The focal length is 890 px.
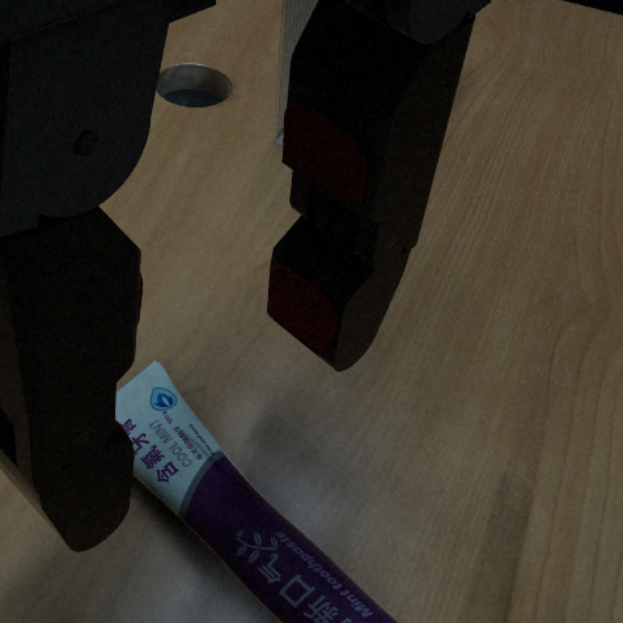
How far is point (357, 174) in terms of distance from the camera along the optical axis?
0.285 m

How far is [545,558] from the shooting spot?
0.366 metres

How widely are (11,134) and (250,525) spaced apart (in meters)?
0.201

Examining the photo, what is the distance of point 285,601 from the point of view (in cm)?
31.1

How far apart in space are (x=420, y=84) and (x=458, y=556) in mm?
188

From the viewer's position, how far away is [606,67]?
0.665 metres

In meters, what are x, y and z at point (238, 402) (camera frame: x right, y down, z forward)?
(-0.033, 0.041, 0.400)

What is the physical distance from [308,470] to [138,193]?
20.1cm

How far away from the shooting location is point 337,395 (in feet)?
1.349

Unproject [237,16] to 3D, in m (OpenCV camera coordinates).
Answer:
(-0.054, -0.206, 0.651)

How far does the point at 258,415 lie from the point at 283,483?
37mm

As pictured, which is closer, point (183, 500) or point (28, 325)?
point (28, 325)

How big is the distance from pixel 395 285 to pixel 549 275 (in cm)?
17.1

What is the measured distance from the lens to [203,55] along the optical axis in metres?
0.608

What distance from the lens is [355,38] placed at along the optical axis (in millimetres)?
276

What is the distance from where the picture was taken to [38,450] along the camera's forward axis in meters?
0.232

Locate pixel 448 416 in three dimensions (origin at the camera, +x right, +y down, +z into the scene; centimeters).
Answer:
(6.1, 4.9, 41.2)

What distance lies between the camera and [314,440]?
39.1 cm
